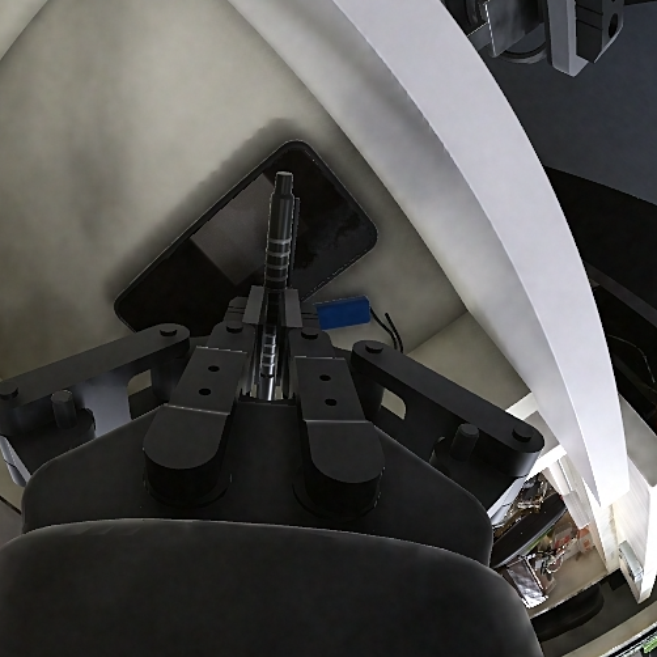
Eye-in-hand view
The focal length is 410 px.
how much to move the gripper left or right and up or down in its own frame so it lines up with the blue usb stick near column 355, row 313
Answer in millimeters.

48 to the right; 33 down

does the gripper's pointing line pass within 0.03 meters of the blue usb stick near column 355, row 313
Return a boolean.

False

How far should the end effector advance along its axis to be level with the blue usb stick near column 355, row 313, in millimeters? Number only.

81

